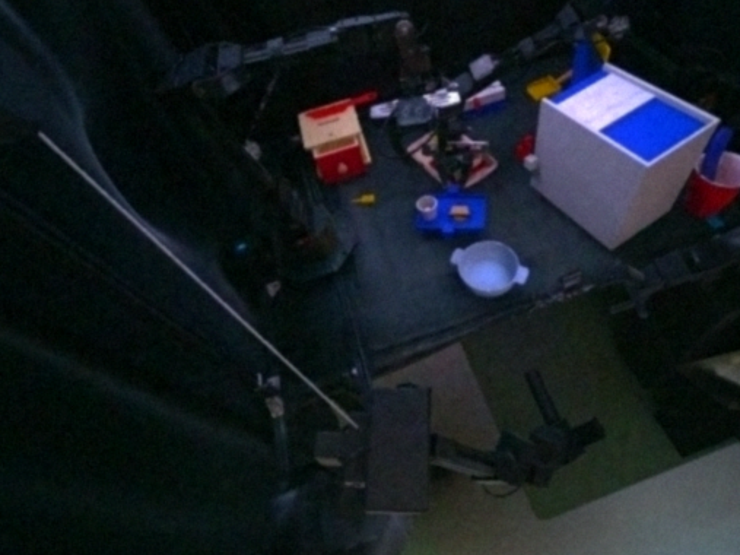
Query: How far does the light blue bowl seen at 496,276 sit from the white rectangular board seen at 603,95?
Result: 39.7 cm
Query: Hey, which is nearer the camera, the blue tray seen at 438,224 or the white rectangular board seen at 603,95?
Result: The white rectangular board
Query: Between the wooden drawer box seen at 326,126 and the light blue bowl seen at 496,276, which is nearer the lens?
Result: The light blue bowl
